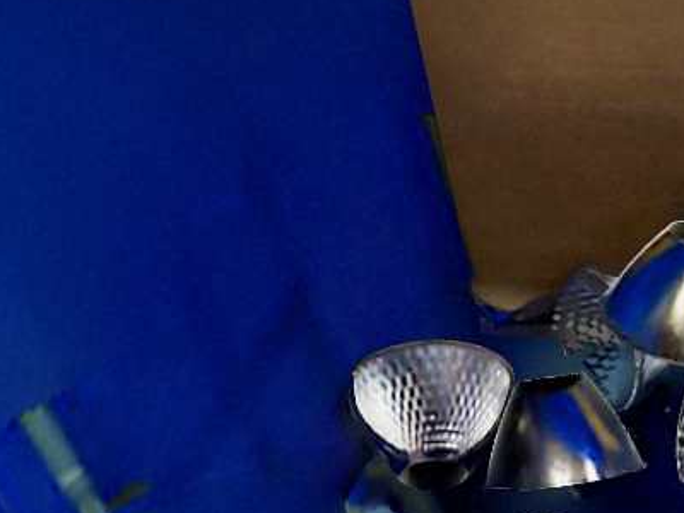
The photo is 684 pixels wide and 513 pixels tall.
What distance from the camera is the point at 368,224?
54.0cm

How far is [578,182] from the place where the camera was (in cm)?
56.3

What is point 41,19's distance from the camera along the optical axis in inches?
14.13

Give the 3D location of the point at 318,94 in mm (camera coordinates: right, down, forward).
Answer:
(-9, -67, 493)

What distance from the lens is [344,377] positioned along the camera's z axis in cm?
53.5

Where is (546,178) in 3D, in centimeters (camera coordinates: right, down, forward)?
(9.9, -3.7, 57.0)

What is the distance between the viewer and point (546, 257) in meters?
0.602

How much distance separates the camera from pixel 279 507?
0.499m

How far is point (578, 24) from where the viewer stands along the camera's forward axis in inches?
20.04

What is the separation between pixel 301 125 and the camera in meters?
0.485

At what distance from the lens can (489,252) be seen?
616 millimetres
